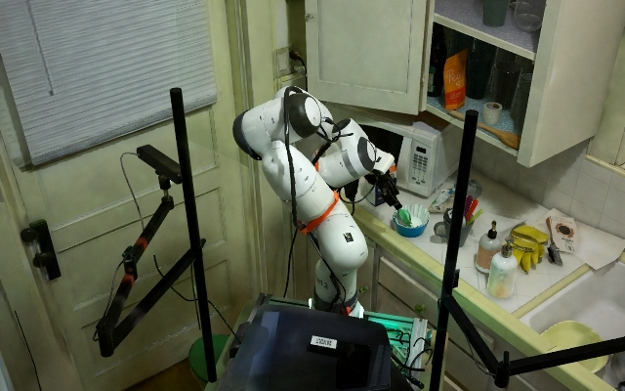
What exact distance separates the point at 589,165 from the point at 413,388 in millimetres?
964

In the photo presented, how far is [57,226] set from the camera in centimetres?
228.1

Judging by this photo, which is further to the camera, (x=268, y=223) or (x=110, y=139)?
(x=268, y=223)

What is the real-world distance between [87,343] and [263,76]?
1247 millimetres

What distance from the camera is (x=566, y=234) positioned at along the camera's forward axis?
2183 millimetres

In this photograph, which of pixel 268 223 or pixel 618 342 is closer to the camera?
pixel 618 342

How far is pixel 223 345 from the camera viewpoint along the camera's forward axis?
274.3cm

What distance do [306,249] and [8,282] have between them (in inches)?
43.93

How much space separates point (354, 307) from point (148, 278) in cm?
113.7

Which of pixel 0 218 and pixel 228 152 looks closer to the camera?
pixel 0 218

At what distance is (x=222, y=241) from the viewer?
9.151 ft

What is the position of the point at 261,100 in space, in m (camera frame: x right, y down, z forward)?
(-0.184, -0.342, 2.388)

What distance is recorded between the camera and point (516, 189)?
242.0 cm

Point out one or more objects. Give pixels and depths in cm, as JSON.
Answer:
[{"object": "drawer", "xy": [426, 304], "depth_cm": 214.9}, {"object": "dark beaker", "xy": [482, 71], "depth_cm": 217.1}, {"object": "wooden utensil", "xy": [507, 137], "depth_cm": 200.9}]

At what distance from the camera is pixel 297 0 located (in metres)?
2.32

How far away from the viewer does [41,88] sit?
1978 mm

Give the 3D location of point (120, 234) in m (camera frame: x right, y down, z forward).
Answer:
(-0.711, 0.143, 2.460)

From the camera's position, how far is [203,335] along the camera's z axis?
167.4cm
